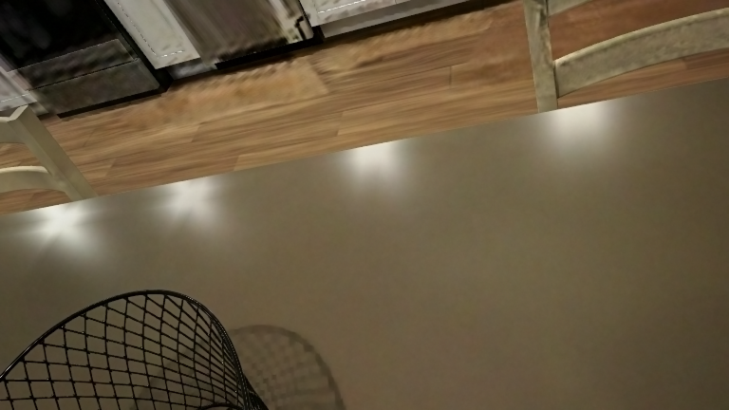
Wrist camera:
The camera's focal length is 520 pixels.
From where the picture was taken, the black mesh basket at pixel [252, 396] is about 27cm away.
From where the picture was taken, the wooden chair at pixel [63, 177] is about 79cm away.
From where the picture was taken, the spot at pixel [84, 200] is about 59cm away.
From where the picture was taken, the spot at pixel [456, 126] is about 186cm away.
